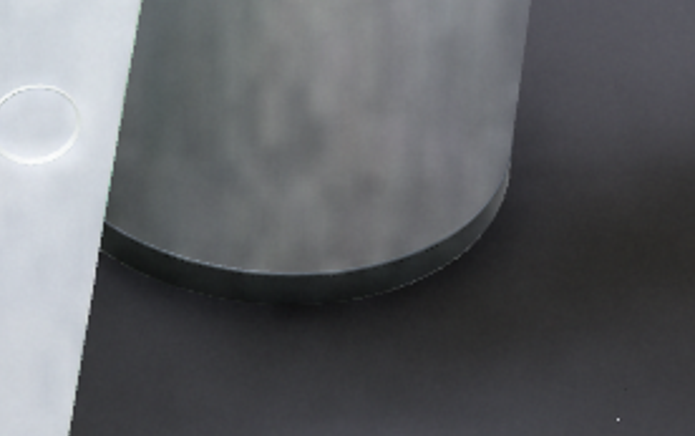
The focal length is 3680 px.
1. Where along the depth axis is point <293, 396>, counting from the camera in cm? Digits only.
68.1
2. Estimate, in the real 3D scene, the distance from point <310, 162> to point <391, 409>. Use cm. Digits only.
4.8
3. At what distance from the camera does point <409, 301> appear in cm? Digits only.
70.4
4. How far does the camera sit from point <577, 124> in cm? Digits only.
74.9
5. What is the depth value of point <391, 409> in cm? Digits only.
68.0
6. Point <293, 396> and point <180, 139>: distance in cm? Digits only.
5.2
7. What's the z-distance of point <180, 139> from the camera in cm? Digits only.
67.8
